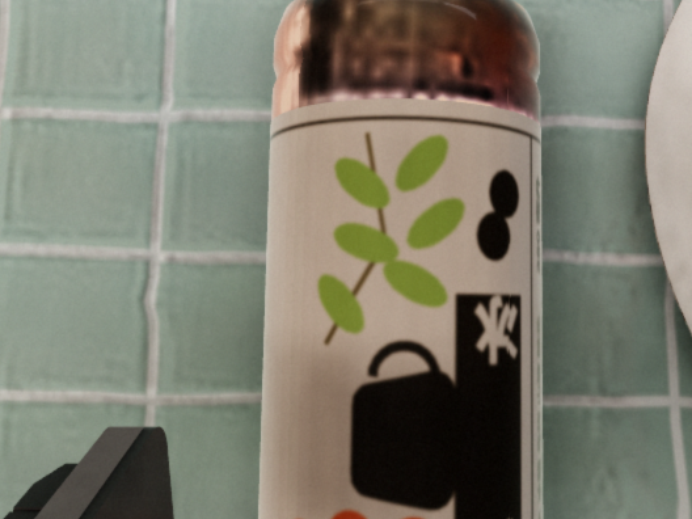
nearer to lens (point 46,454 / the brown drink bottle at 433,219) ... brown drink bottle at 433,219
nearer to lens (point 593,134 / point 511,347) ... point 511,347
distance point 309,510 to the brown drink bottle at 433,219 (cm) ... 6.2
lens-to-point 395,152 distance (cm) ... 17.2
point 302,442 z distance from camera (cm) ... 17.7
